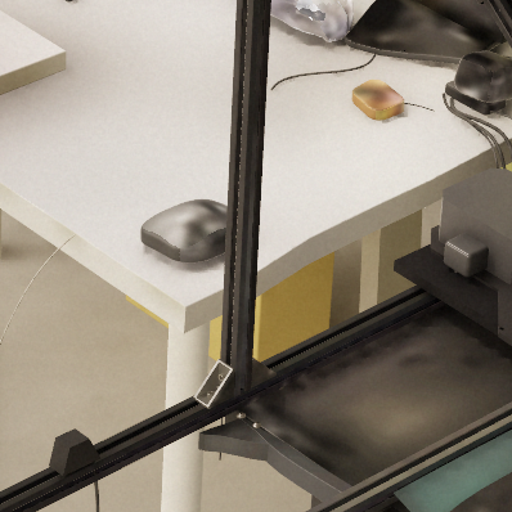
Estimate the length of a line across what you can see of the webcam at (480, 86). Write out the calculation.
Actual size ≈ 5.9 cm
Edges: (470, 107), (498, 55)
Apparent size = √((498 - 470)² + (107 - 55)²) = 59 px
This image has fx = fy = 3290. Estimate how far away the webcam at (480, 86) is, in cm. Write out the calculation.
Distance = focal length · actual size / apparent size = 3290 · 5.9 / 59 = 329.0 cm
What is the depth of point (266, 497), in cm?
387.6
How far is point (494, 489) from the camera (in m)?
2.68
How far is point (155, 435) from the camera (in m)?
2.69
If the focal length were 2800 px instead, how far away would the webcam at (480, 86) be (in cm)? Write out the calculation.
Distance = focal length · actual size / apparent size = 2800 · 5.9 / 59 = 280.0 cm
